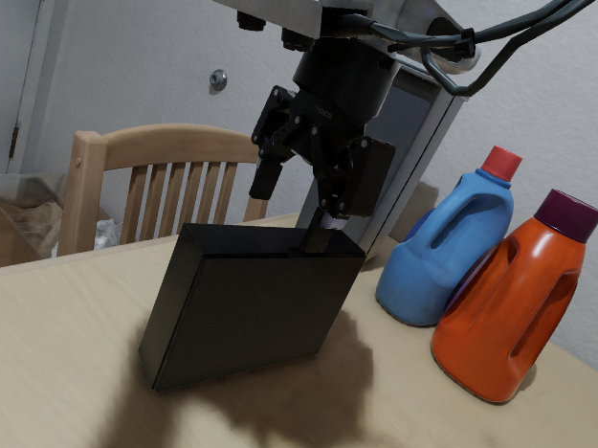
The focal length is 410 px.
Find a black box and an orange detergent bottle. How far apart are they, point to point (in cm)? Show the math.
Black box: at (240, 300), depth ~ 35.8 cm
Orange detergent bottle: at (492, 323), depth ~ 52.6 cm
Offset across the image ~ 29.9 cm
Depth offset = 52.6 - 35.8 = 16.8 cm
Total distance = sqrt(offset across the image**2 + depth offset**2) = sqrt(29.9**2 + 16.8**2) = 34.3 cm
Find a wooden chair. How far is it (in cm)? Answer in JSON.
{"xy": [90, 146], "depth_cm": 54.1}
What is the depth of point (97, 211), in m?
0.580
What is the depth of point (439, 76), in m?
0.200
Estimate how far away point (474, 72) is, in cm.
88.3
